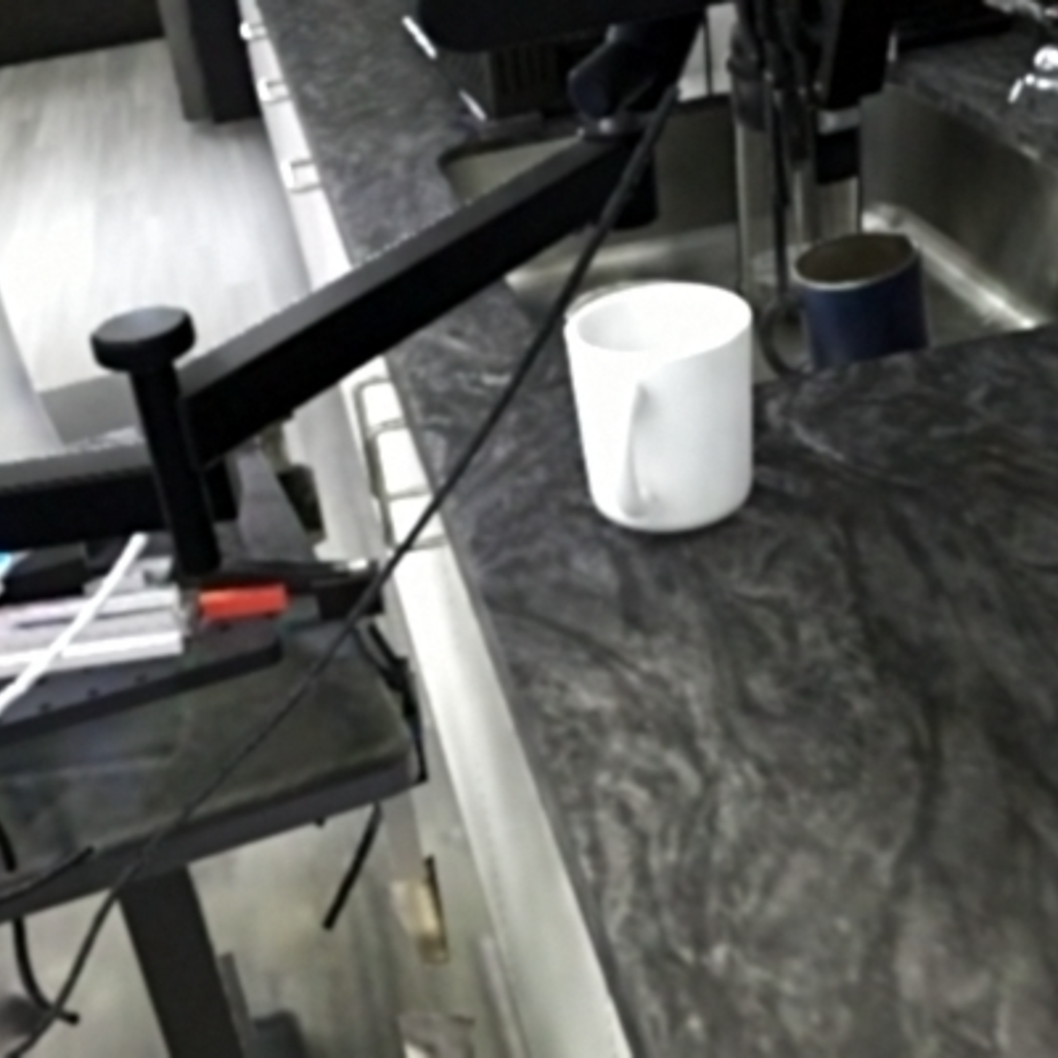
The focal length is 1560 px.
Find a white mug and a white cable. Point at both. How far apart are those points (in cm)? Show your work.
White mug: pixel (659, 437), depth ≈ 67.8 cm
White cable: pixel (130, 554), depth ≈ 66.4 cm
Gap in the image plane ≈ 23.2 cm
Depth gap = 67.8 - 66.4 = 1.4 cm
Straight-line distance = √(gap in the image plane² + depth gap²) = √(23.2² + 1.4²) = 23.2 cm
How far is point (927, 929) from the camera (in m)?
0.483
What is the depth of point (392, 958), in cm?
160.8
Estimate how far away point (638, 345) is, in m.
0.735
